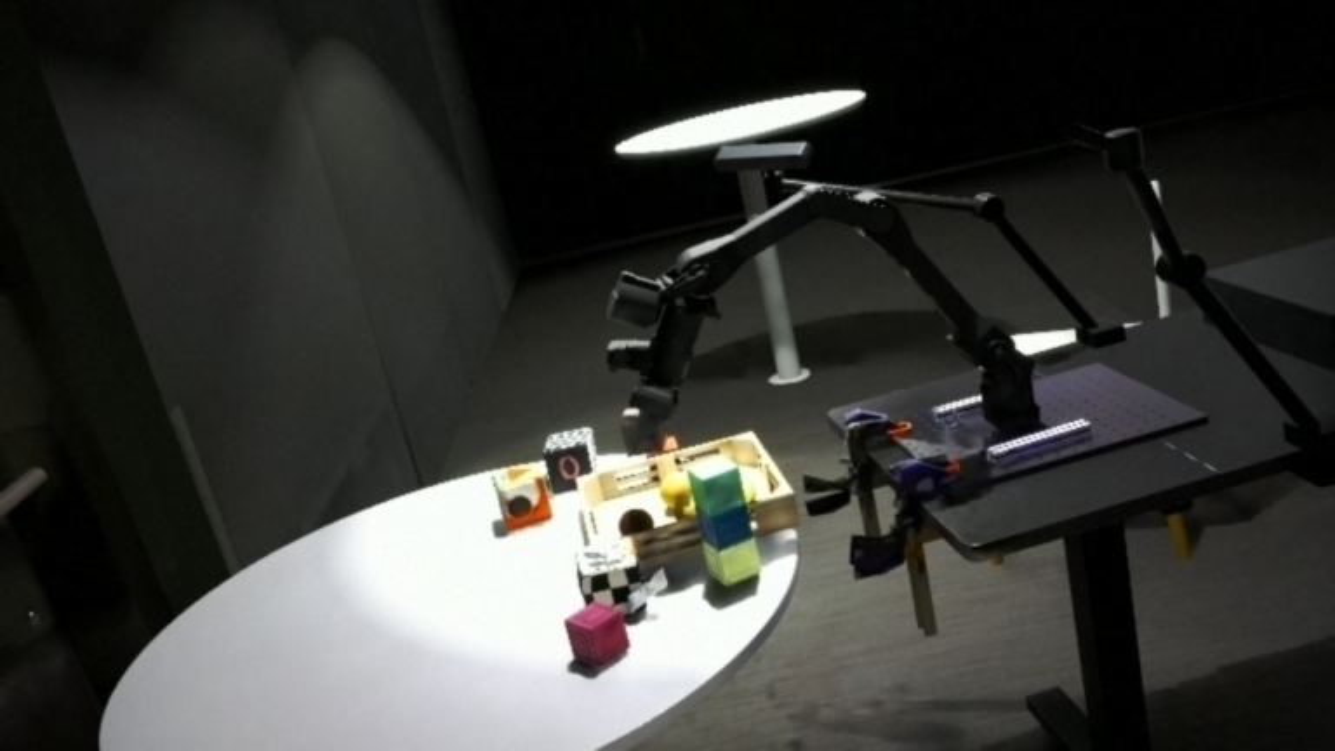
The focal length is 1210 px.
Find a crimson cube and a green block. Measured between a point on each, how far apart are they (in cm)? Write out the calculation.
Crimson cube: at (604, 642), depth ≈ 146.6 cm
Green block: at (706, 482), depth ≈ 154.0 cm
Gap in the image plane ≈ 22.7 cm
Depth gap = 154.0 − 146.6 = 7.4 cm
Distance = √(gap in the image plane² + depth gap²) = √(22.7² + 7.4²) = 23.9 cm
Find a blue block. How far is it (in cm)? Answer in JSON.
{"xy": [725, 536], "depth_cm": 157.1}
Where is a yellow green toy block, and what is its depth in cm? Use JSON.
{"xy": [727, 567], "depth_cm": 158.3}
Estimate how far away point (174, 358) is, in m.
2.415
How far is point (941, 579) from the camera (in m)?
2.902
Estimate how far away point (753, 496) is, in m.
1.778
